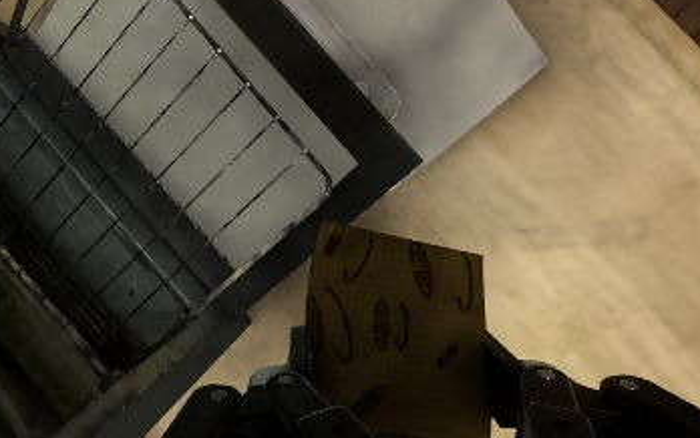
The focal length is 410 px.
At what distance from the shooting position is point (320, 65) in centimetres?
22.6

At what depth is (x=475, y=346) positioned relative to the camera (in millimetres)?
145

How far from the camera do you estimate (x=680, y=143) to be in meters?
0.263

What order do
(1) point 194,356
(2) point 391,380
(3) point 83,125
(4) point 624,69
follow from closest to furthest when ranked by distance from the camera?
(2) point 391,380
(1) point 194,356
(4) point 624,69
(3) point 83,125

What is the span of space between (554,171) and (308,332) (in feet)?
0.673

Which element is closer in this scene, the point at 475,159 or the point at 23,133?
the point at 475,159

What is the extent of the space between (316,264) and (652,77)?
23.3 cm

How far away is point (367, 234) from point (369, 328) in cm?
3.7

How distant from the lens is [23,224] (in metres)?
0.305

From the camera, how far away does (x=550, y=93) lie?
268 millimetres

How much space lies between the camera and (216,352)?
256mm

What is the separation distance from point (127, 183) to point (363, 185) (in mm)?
182

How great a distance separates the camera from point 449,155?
28.2 cm

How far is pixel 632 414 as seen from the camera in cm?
11.0

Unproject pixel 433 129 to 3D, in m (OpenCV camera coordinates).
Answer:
(0.052, -0.057, 0.278)

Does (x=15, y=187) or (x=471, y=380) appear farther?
(x=15, y=187)

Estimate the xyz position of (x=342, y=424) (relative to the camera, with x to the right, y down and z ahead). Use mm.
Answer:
(-2, 46, 87)

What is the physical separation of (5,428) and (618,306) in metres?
0.490

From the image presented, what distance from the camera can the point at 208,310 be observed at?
0.285m

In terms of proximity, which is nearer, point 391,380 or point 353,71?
point 391,380

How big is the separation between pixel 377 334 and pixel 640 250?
21.4cm

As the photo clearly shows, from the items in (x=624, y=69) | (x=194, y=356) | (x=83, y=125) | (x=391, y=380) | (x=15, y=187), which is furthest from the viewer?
(x=15, y=187)

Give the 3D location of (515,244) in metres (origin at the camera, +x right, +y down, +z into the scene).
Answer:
(0.107, 0.018, 0.285)
